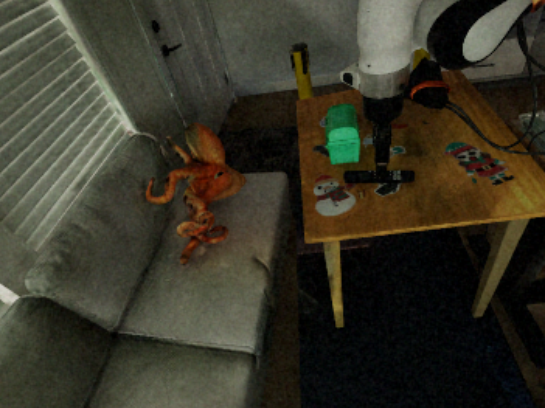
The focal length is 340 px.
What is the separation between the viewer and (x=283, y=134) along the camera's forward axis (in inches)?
105.18

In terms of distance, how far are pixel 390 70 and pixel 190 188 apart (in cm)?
117.1

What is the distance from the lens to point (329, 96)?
3.671 feet

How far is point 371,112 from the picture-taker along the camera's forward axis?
65.4cm

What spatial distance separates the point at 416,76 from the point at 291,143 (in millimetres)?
1940

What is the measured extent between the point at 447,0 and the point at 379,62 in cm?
11.7

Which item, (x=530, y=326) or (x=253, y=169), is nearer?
(x=530, y=326)

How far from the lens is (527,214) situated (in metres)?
0.66

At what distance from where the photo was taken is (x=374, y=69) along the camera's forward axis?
1.924 ft

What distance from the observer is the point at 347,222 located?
736 millimetres

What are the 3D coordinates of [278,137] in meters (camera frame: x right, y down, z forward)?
(0.049, -0.522, 2.656)

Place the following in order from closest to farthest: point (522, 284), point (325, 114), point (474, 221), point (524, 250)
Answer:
point (474, 221), point (325, 114), point (524, 250), point (522, 284)

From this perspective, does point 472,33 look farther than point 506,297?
No

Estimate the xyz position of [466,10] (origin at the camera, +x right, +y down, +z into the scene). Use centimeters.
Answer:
(25.9, -25.9, 47.1)

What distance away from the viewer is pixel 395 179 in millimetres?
775

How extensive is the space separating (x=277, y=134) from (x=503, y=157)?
2026 millimetres

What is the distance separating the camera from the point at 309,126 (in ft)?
3.36

